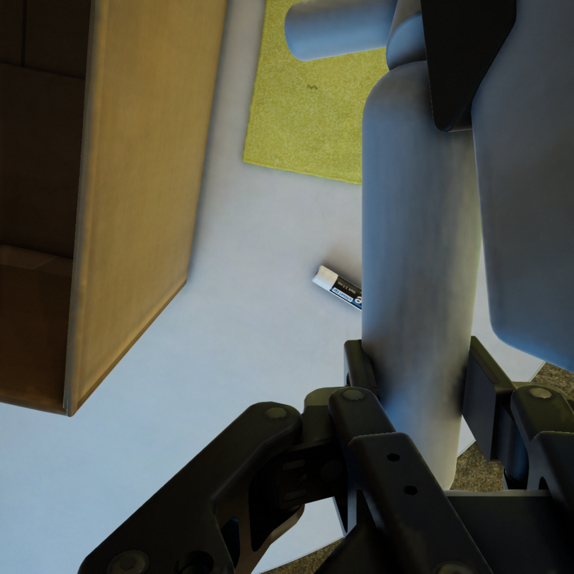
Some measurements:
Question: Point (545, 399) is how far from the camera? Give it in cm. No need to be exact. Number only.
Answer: 12

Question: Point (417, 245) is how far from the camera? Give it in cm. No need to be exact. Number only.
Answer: 13

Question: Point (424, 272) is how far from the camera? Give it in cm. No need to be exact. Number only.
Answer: 13

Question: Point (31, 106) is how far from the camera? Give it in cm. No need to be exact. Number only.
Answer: 50

